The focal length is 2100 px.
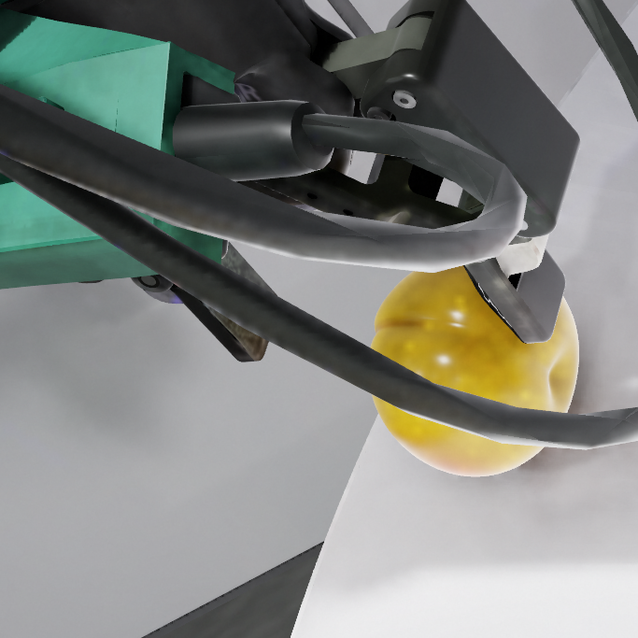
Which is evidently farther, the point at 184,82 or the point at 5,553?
the point at 5,553

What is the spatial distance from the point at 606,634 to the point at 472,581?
0.157ft

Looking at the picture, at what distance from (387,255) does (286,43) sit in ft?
0.738

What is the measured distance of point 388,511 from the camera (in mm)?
605

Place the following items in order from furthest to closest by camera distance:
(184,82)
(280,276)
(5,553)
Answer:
(5,553) → (280,276) → (184,82)

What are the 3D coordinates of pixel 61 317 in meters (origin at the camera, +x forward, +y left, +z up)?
(1.463, 0.179, 0.001)

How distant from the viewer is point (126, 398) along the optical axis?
5.003 ft

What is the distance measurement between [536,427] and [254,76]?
0.690ft

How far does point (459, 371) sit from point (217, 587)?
115.8 cm

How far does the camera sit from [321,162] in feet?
1.182

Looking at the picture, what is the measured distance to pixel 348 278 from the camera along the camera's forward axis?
4.852 ft

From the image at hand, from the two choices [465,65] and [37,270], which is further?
[465,65]

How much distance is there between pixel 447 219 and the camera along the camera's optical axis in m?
0.491

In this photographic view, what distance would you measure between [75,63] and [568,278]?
270 mm

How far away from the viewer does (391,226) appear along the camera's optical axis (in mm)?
248

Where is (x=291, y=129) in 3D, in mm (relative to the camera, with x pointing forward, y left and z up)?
(356, 5, 32)

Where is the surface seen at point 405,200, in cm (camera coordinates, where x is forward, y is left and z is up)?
(49.0, -2.0, 2.8)

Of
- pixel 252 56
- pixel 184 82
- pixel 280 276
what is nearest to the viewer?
pixel 184 82

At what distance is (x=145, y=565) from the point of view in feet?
5.417

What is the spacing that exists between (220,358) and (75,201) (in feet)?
4.169

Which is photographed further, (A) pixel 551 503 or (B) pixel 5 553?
(B) pixel 5 553

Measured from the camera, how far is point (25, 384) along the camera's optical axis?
150.1 cm

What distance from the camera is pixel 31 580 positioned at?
1.643 m
